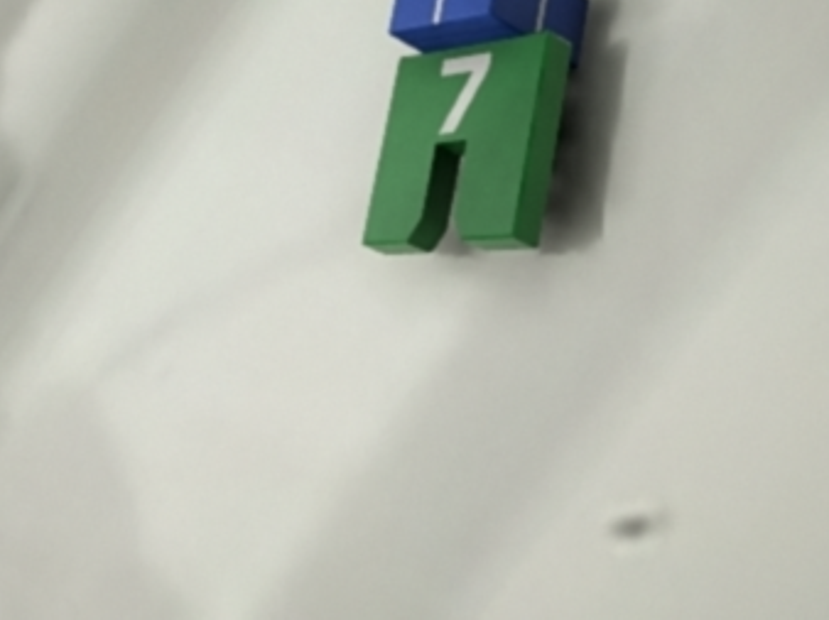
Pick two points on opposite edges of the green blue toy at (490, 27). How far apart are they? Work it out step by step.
Actual size ≈ 3.0 cm
Endpoints: (392, 11), (580, 42)
Size in the image = √((580 − 392)² + (42 − 11)²) = 191 px
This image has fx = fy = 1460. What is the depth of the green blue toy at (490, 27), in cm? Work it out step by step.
Depth = focal length × actual size ÷ size in the image = 1460 × 3.0 ÷ 191 = 22.9 cm
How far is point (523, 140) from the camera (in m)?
0.211
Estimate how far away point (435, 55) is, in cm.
23.2
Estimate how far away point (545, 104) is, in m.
0.214
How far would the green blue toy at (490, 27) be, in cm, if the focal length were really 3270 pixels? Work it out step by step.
Depth = focal length × actual size ÷ size in the image = 3270 × 3.0 ÷ 191 = 51.4 cm
